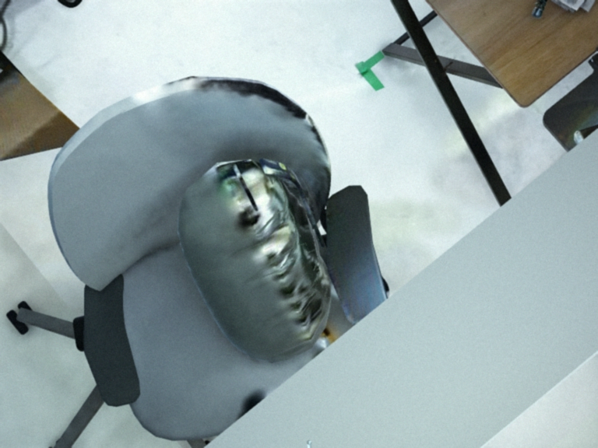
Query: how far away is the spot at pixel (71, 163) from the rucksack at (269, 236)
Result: 0.40 m
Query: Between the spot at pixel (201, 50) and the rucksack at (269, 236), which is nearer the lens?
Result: the rucksack at (269, 236)
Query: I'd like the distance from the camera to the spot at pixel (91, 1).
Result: 5.16 m
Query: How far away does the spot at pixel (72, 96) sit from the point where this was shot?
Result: 5.11 m
